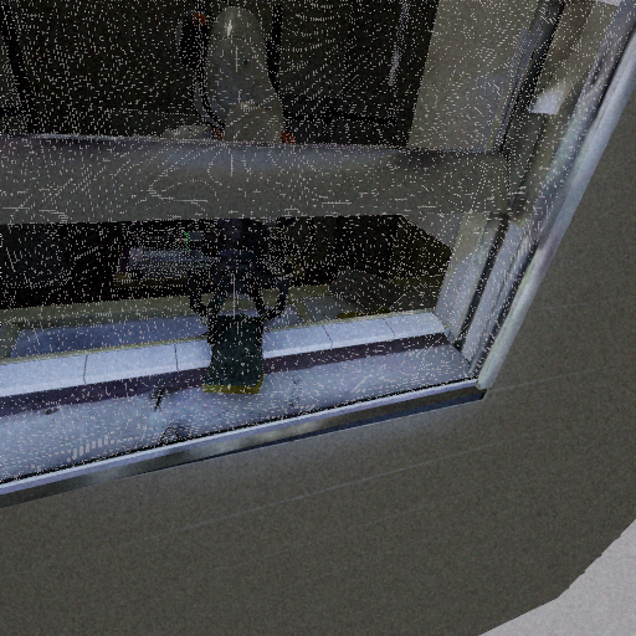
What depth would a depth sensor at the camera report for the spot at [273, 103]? 696mm
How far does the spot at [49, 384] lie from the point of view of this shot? 464mm
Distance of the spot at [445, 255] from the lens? 2236mm
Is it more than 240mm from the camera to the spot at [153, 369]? Yes
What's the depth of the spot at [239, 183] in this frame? 379mm
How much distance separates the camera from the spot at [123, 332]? 1055mm
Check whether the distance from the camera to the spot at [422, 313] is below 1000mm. Yes
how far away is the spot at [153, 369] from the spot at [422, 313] 444mm
